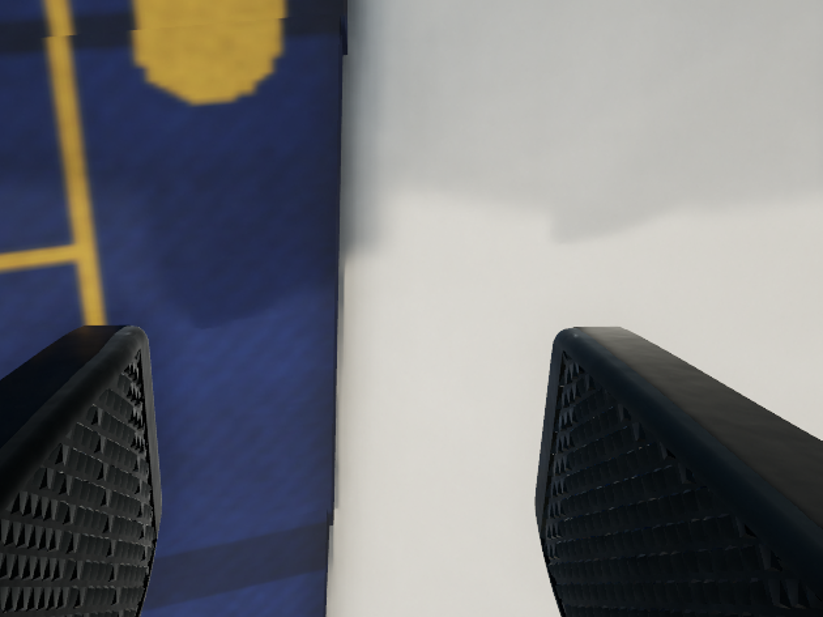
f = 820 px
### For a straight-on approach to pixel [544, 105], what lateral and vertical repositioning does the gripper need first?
2.6 centimeters right, 2.0 centimeters up

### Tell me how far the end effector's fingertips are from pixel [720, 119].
7.0 centimeters

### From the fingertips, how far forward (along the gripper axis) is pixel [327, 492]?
3.1 centimeters

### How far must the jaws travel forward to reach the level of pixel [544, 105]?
3.8 centimeters

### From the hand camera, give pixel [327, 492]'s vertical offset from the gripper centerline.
3.5 centimeters down

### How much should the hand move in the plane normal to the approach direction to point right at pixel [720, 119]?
5.1 centimeters right, 1.6 centimeters up

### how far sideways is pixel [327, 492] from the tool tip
0.2 centimeters left

